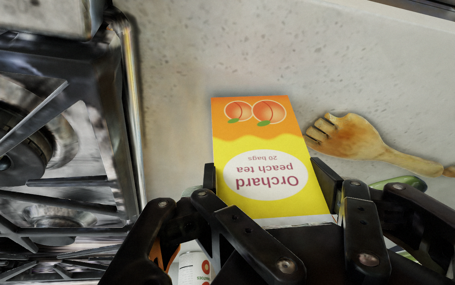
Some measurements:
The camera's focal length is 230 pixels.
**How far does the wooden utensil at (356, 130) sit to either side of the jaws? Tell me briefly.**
About 117 mm to the right, I think.

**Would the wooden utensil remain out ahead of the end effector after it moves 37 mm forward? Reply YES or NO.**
YES

